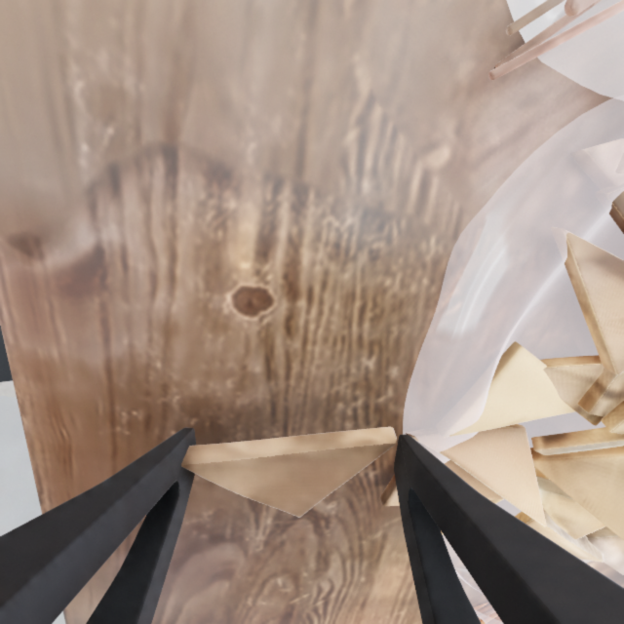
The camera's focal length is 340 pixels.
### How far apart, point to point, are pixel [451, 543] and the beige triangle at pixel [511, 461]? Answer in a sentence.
I'd say 0.095 metres.

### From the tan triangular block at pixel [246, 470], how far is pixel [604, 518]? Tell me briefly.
Somewhere around 0.134 metres.

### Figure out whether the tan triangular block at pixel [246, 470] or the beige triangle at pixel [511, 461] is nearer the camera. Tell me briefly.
Should be the tan triangular block.

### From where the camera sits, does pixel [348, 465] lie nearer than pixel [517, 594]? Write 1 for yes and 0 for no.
0

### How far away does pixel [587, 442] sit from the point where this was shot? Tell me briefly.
About 0.132 metres.

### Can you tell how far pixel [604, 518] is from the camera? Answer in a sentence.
It's roughly 0.125 metres from the lens.

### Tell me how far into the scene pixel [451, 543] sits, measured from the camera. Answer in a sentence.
It's about 0.067 metres away.

